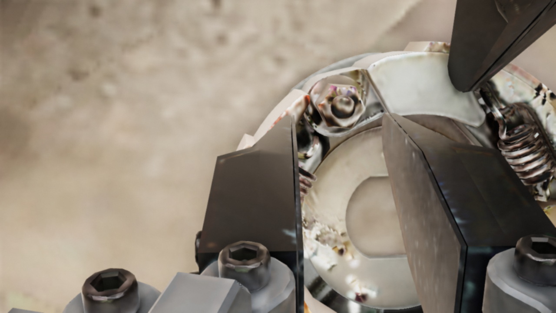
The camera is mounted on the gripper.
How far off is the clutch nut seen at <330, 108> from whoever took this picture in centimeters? 15.6 cm.
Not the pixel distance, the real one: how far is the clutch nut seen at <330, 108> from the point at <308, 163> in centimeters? 2.0 cm.
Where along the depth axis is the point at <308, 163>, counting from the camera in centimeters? 17.1 cm.
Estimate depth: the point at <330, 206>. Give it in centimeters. 18.7 cm.
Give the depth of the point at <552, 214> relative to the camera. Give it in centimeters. 17.3 cm.
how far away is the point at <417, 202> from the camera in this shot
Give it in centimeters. 9.8 cm.
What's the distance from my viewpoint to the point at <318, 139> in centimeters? 16.6 cm.
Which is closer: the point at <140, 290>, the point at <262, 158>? The point at <140, 290>.
